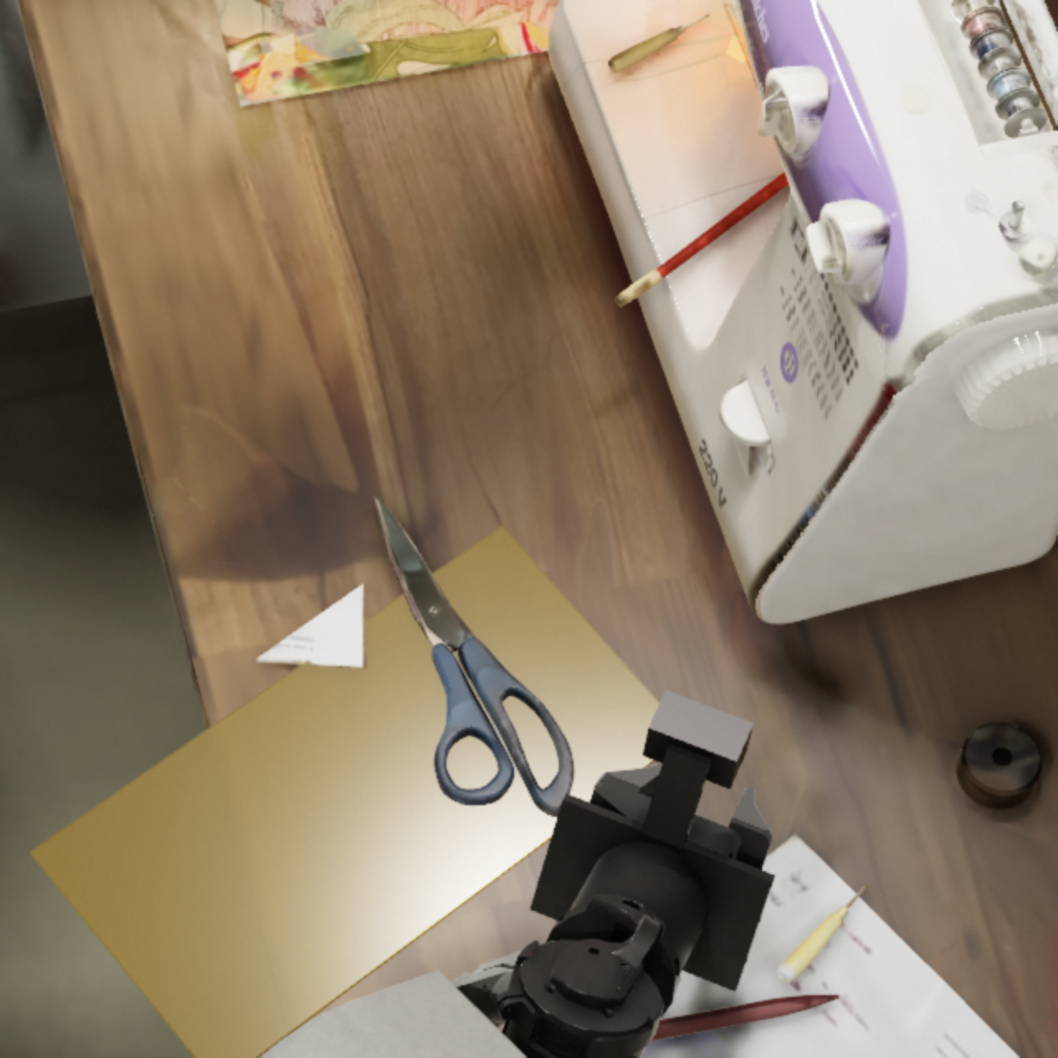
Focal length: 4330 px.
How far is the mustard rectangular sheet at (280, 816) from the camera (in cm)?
221.6
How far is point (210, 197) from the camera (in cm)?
229.6
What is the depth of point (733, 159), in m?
2.20
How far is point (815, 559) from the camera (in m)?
2.10
